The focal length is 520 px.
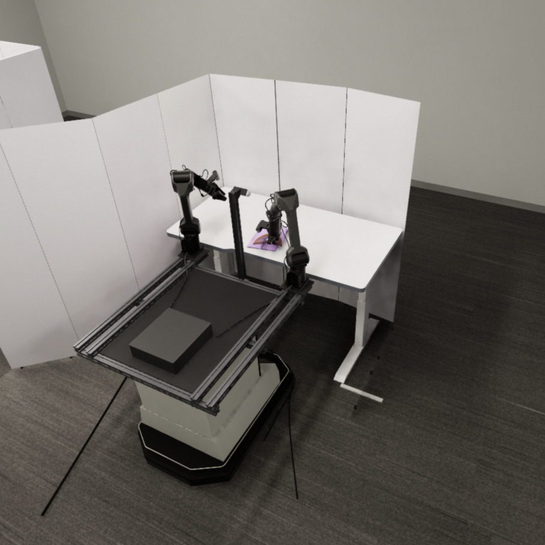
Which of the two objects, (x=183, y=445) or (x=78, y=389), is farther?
(x=78, y=389)

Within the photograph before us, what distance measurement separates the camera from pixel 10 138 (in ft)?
7.83

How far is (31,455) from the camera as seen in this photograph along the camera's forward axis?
8.689 feet

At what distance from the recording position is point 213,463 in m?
2.38

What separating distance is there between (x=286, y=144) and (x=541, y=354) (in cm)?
194.6

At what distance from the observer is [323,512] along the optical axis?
7.552 ft

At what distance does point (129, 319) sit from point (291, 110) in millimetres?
1410

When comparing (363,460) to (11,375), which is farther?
(11,375)

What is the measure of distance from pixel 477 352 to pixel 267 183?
5.339 ft

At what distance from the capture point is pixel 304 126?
2849 mm

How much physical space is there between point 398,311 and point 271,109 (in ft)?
4.93

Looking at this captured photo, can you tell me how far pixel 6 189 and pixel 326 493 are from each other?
2.07 metres

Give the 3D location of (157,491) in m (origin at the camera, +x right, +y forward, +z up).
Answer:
(-0.540, 2.439, -1.036)

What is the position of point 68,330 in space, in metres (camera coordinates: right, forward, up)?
(-1.184, 3.063, -0.339)

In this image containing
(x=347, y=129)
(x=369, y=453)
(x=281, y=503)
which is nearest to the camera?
(x=281, y=503)

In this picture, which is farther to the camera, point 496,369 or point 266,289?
point 496,369

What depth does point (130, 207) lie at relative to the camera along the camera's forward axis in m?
2.78

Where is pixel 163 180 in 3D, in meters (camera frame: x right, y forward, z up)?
(-0.601, 2.900, 0.506)

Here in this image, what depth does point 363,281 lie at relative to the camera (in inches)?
97.80

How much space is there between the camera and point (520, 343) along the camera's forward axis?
10.045 ft

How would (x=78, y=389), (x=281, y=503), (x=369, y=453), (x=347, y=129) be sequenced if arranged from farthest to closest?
1. (x=78, y=389)
2. (x=347, y=129)
3. (x=369, y=453)
4. (x=281, y=503)

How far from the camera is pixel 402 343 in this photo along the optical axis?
3124 millimetres

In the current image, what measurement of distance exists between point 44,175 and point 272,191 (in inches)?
50.06
